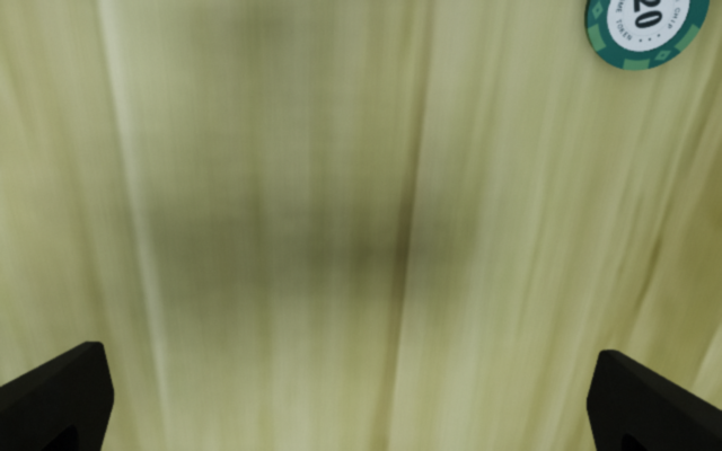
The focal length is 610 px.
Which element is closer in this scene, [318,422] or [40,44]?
[40,44]

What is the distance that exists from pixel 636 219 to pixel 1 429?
0.756 feet

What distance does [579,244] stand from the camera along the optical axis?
250 mm

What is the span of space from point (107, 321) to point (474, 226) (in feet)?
0.532

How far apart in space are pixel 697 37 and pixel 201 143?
17.9 centimetres

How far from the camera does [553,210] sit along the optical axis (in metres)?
0.243

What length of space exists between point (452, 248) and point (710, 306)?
119 millimetres

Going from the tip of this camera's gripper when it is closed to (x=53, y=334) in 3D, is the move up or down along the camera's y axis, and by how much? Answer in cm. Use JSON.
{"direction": "down", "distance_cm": 2.1}

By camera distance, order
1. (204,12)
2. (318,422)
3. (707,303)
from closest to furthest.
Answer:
(204,12) → (707,303) → (318,422)

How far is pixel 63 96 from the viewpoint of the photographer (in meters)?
0.217

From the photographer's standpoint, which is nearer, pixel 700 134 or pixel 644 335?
pixel 700 134

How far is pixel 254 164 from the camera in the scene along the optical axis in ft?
0.758

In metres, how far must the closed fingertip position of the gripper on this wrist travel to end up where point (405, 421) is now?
0.198

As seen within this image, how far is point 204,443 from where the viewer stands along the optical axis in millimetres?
303

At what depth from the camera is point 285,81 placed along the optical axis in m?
0.216

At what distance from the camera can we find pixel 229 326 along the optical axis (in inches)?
10.54

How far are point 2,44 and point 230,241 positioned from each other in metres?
0.105

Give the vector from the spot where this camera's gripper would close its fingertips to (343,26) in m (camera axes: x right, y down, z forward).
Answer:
(-0.004, -0.094, 0.094)

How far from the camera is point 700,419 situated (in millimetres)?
81

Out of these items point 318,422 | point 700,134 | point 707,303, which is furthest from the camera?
point 318,422

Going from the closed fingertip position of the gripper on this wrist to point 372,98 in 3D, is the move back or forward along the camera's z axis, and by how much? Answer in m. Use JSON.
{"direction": "forward", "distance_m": 0.106}

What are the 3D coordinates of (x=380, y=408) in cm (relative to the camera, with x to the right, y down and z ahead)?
(0.9, 8.8, 29.3)

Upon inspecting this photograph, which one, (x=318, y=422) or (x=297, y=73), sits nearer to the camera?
(x=297, y=73)

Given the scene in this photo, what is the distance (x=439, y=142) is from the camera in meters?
0.228

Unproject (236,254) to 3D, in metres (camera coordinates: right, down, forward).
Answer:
(-0.051, 0.012, 0.250)

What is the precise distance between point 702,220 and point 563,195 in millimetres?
59

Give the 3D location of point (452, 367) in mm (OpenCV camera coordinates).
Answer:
(42, 65, 281)
